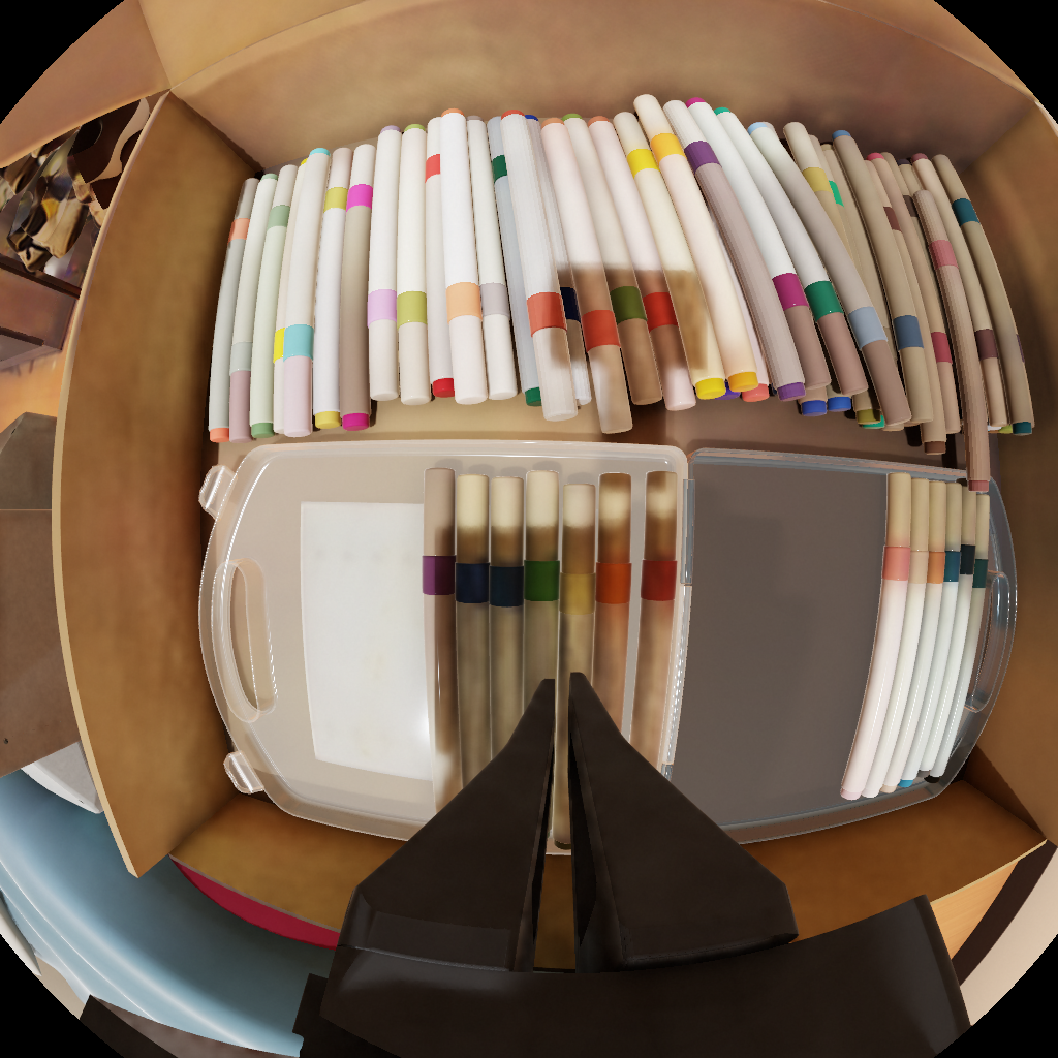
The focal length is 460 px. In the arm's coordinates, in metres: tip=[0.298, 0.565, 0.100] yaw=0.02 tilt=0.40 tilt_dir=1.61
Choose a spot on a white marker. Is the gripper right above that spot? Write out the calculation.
White marker: at (458, 204)
Where the gripper would land: (561, 663)
Error right in the image ≈ -0.033 m
Error up in the image ≈ 0.149 m
Image right, in the arm's axes = (cos(yaw), sin(yaw)) = (cos(0.02), sin(0.02)) = (1.000, 0.020)
Image up, in the arm's axes = (-sin(yaw), cos(yaw)) = (-0.020, 1.000)
Move = error right · image right + error up · image up = -0.033 · (1.000, 0.020) + 0.149 · (-0.020, 1.000) = (-0.036, 0.148) m
Goal = tip + move = (0.298, 0.565) + (-0.036, 0.148) = (0.262, 0.713) m
Distance to move = √((-0.036)² + 0.148²) = 0.152 m
Lined up (within 0.02 m)? 0.152 ≥ 0.02, so no
